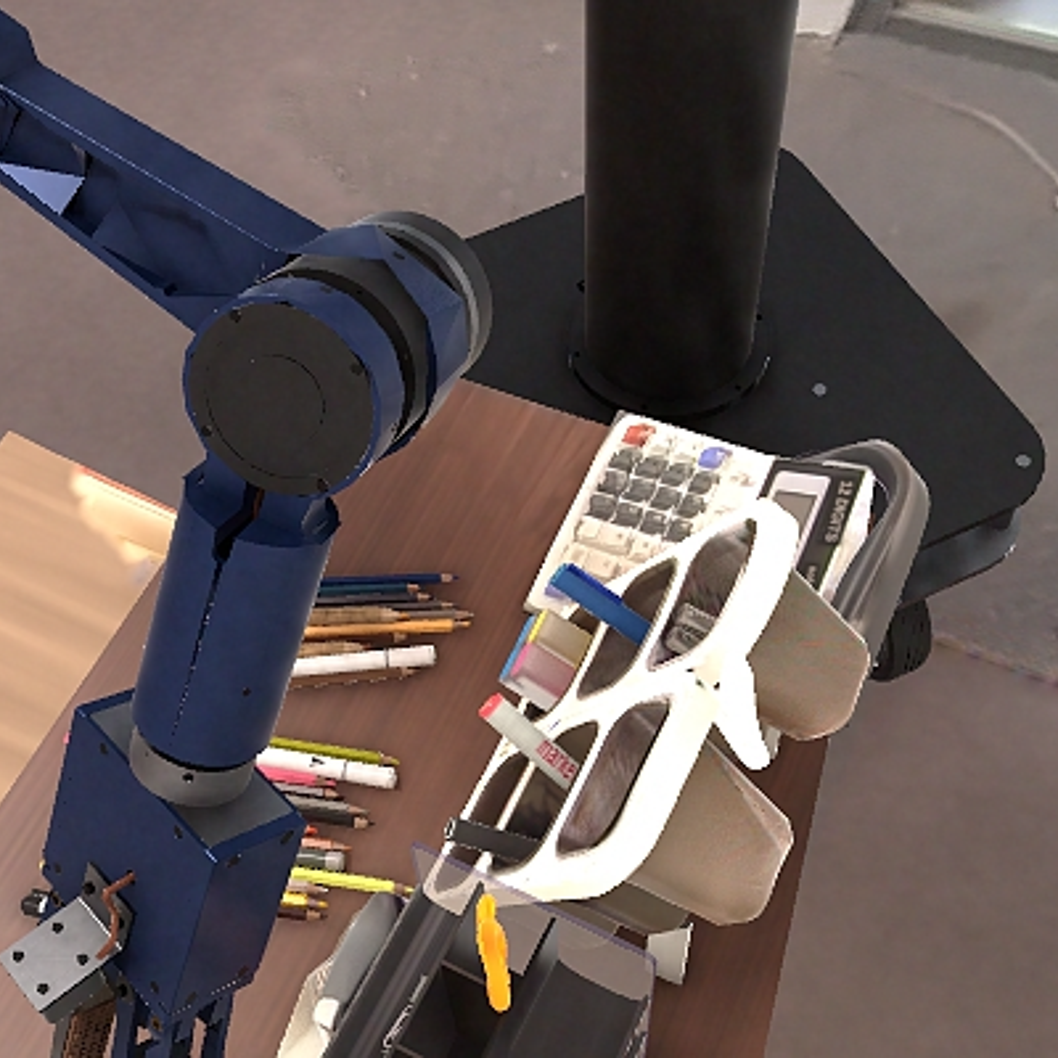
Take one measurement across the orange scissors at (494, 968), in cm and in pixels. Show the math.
Actual size ≈ 5.1 cm
Endpoints: (485, 894), (500, 1010)
Size in the image = √((500 − 485)² + (1010 − 894)²) = 117 px
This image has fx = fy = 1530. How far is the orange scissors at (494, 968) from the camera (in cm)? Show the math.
Depth = focal length × actual size ÷ size in the image = 1530 × 5.1 ÷ 117 = 66.7 cm
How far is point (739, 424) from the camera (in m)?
1.42
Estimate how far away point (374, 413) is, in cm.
42.7
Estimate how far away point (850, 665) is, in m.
0.73
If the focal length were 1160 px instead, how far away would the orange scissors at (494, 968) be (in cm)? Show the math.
Depth = focal length × actual size ÷ size in the image = 1160 × 5.1 ÷ 117 = 50.6 cm
